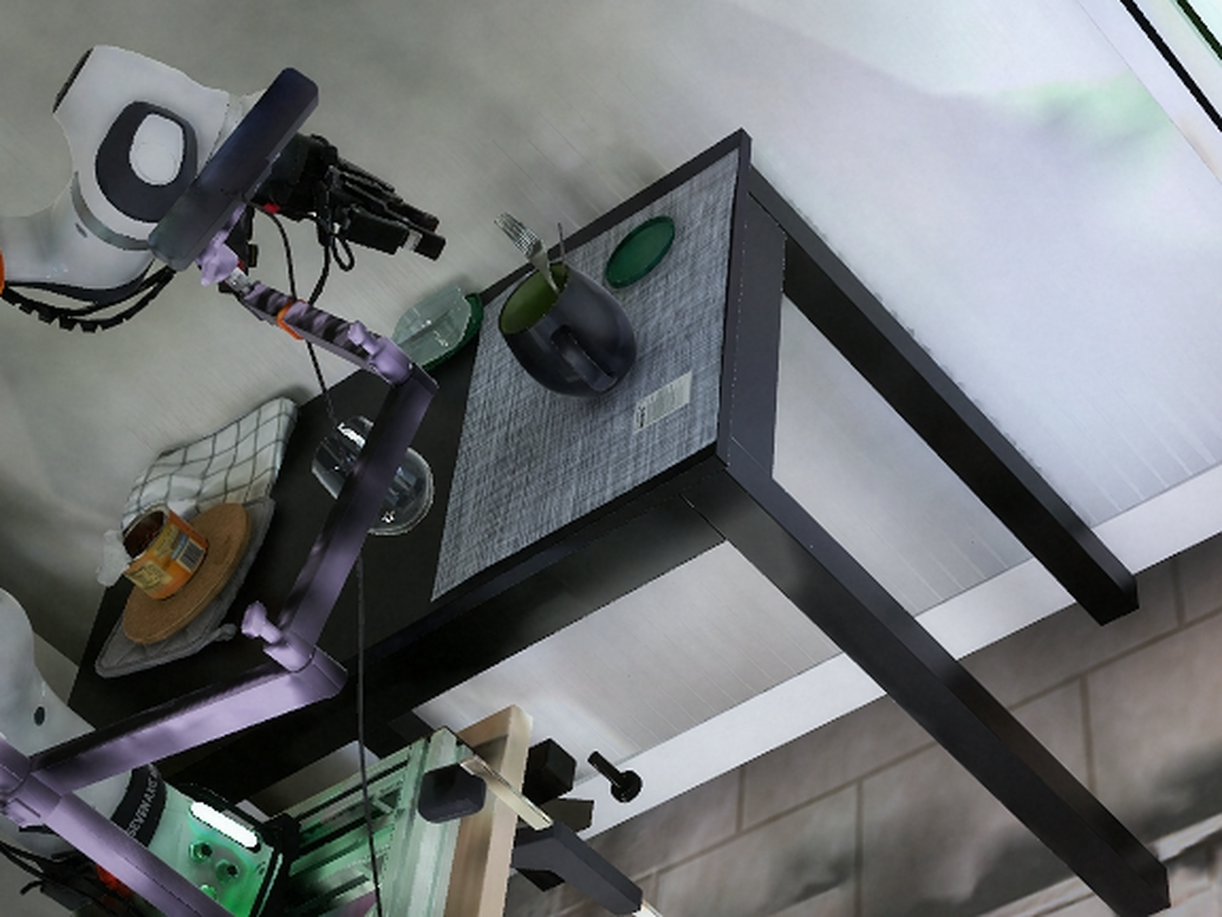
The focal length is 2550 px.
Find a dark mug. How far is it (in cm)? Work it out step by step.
Pixel: (578, 349)
Endpoints: (519, 284), (619, 383)
Size in pixels = sqrt((619 - 519)**2 + (383 - 284)**2) = 141 px
Real size ~ 13.4 cm
Depth = focal length * real size / size in pixels = 2550 * 13.4 / 141 = 242.3 cm
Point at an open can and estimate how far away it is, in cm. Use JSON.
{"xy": [160, 559], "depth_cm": 266.3}
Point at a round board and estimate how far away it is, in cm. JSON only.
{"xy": [223, 540], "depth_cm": 269.3}
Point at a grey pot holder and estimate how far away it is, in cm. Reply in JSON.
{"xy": [206, 629], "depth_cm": 260.2}
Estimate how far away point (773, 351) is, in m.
2.400
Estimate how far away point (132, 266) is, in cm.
218.4
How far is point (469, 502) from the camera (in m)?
2.419
